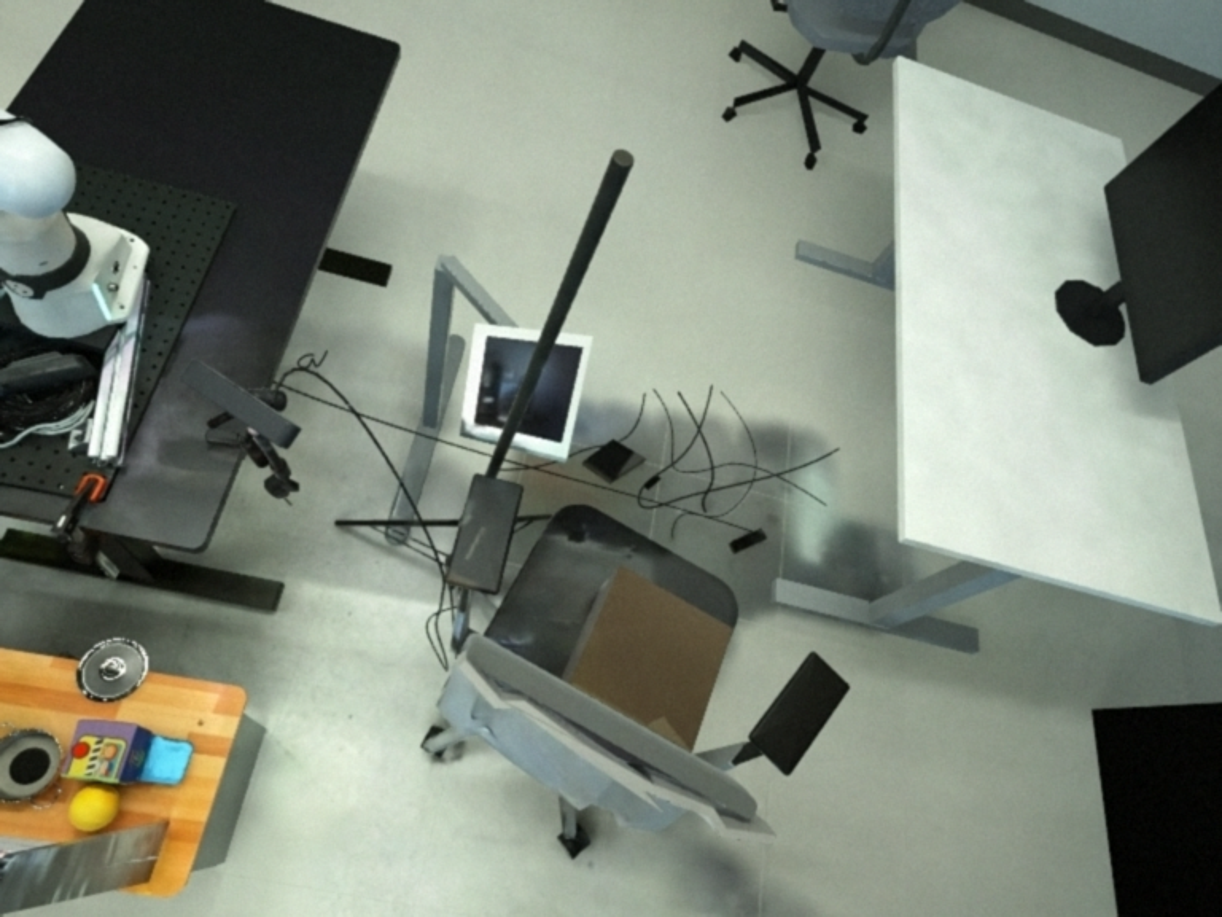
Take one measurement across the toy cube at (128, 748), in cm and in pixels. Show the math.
Actual size ~ 8.6 cm
Opposite edges: (124, 784), (131, 722)
Size in the image = sqrt((131 - 124)**2 + (784 - 722)**2) = 62 px
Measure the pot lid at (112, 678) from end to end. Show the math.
Actual size ~ 9.8 cm
Opposite edges: (112, 638), (112, 702)
Size in the image = 702 - 638 = 64 px
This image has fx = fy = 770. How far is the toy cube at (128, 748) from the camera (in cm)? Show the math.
Distance = focal length * actual size / size in the image = 770 * 8.6 / 62 = 106.8 cm
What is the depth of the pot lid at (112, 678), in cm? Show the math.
Distance = focal length * actual size / size in the image = 770 * 9.8 / 64 = 117.9 cm
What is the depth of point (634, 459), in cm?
221.9
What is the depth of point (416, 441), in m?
2.083
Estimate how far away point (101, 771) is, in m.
1.075
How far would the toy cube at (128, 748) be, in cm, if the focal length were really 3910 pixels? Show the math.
Distance = focal length * actual size / size in the image = 3910 * 8.6 / 62 = 542.4 cm
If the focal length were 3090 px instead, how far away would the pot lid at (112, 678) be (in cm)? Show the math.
Distance = focal length * actual size / size in the image = 3090 * 9.8 / 64 = 473.2 cm
